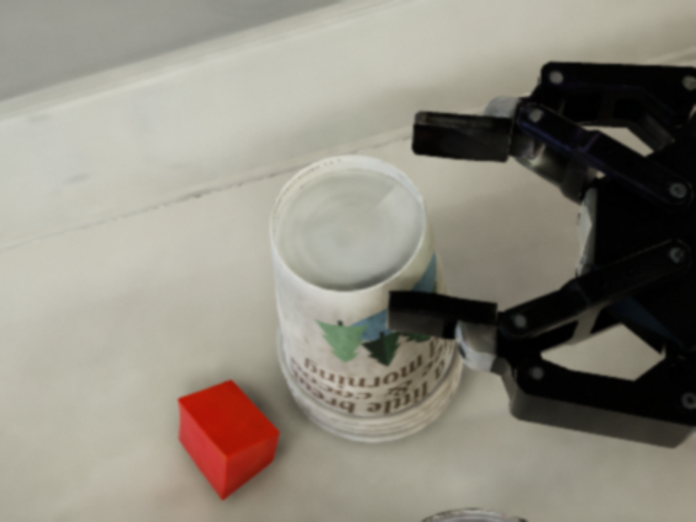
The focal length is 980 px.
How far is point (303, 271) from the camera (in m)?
0.380
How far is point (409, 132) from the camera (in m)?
0.556
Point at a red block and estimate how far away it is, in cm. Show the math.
Location: (225, 429)
Edges: (195, 391), (256, 474)
Apparent span = sqrt((256 - 195)^2 + (474 - 391)^2) = 103 px
Actual span ≈ 5.1 cm
Distance = focal length * actual span / apparent span = 980 * 5.1 / 103 = 48.5 cm
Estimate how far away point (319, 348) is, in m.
0.406
